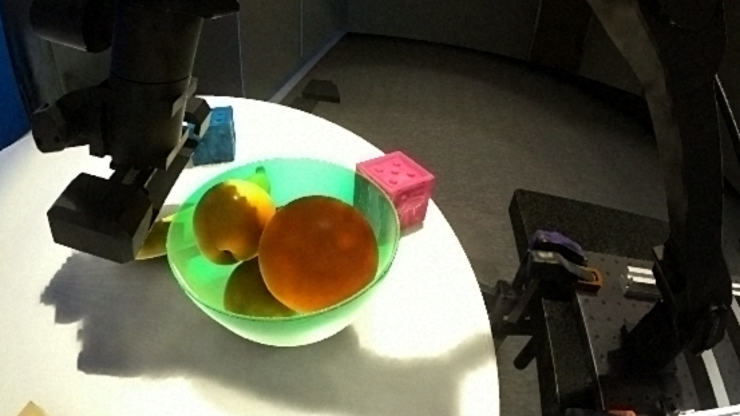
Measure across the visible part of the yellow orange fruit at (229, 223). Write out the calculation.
Real size ≈ 5.8 cm
Endpoints: (213, 263), (247, 182)
Size in pixels = √((247 − 213)² + (263 − 182)²) = 88 px
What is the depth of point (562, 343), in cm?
34.8
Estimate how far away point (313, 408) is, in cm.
22.3
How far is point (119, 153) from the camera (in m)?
0.209
